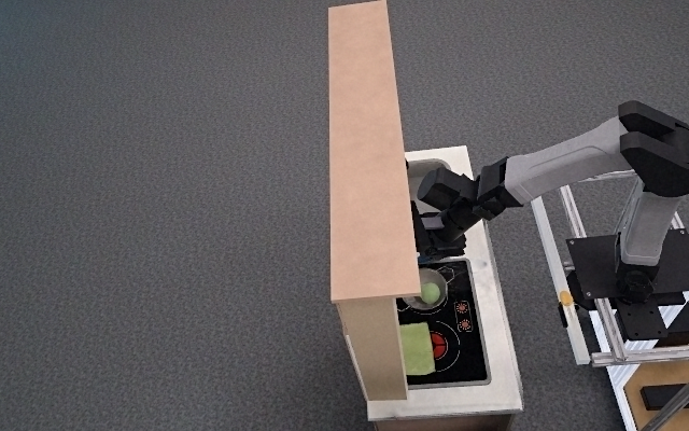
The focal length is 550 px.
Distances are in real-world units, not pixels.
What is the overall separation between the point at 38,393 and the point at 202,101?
1446 mm

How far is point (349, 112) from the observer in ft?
2.862

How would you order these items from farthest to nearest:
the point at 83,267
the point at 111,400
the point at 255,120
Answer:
the point at 255,120, the point at 83,267, the point at 111,400

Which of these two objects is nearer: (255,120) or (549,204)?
(549,204)

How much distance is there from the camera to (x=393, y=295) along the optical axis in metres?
0.672

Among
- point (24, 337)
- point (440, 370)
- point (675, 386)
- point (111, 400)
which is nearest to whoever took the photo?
point (440, 370)

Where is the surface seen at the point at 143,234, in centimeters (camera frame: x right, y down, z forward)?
(-80.8, 7.6, 222.6)

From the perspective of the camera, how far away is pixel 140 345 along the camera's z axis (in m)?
1.927

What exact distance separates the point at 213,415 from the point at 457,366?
1.007m

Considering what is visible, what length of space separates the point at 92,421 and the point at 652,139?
1787 millimetres

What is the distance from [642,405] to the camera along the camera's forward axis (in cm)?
150.5

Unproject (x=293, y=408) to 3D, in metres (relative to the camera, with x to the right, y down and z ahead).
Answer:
(-0.159, 0.601, 1.720)

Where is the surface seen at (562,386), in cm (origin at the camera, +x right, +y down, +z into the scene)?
(65.0, 50.9, 164.8)

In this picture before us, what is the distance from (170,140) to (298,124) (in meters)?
0.599

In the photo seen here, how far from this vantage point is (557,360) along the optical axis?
169.6 cm

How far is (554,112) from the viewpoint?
7.580 ft

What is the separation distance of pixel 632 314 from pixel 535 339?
74.5cm

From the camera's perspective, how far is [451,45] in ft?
8.738

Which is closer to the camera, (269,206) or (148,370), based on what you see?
(148,370)

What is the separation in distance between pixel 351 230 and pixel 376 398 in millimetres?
417

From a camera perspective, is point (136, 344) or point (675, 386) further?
point (136, 344)

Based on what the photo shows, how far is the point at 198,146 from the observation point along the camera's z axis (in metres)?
2.490

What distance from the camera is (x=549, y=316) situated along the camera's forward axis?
5.852 feet
